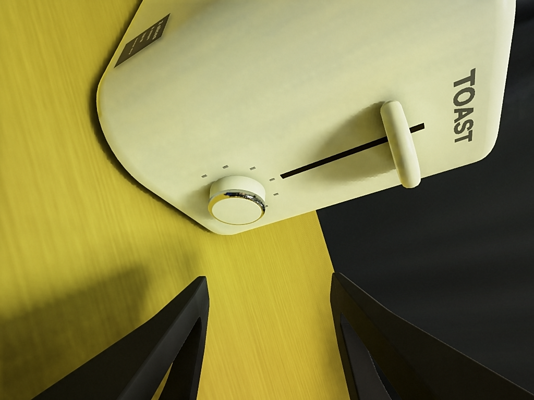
Prompt: Is the spot at (61, 65) positioned less than 5.7 centimetres from the arm's fingertips? Format: JSON
Response: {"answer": false}

Prompt: What's the along-axis gap between the gripper tips and the spot at (369, 150)? Give it in centimeters. Format: JSON
Response: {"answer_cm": 3.4}

Prompt: If the gripper moves 10 centimetres in the direction it points, is it still short of the spot at (209, 295), or not? Format: JSON
Response: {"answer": false}

Prompt: To center the gripper on the spot at (369, 150), go left or right? Format: JSON
Response: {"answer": "right"}

Prompt: In order to align with the spot at (209, 295), should the arm translate left or right? Format: JSON
Response: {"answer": "left"}

Prompt: Report the spot at (209, 295)'s offset above or below the gripper's aim line in the tool frame. Give it in centimeters. Format: JSON Positive means down.
Response: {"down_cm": 5.0}

